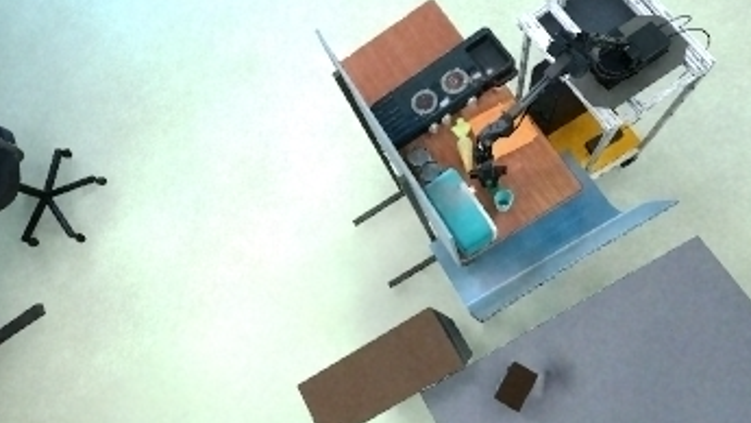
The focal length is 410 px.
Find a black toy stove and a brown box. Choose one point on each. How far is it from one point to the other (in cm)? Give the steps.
Black toy stove: at (408, 118), depth ≈ 129.9 cm
Brown box: at (512, 387), depth ≈ 104.8 cm
Offset across the image ≈ 82.6 cm
Depth offset = 129.9 − 104.8 = 25.1 cm
Straight-line distance = √(offset across the image² + depth offset²) = √(82.6² + 25.1²) = 86.3 cm
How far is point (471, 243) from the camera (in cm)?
109.2
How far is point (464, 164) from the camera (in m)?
1.26
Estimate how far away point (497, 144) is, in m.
1.26
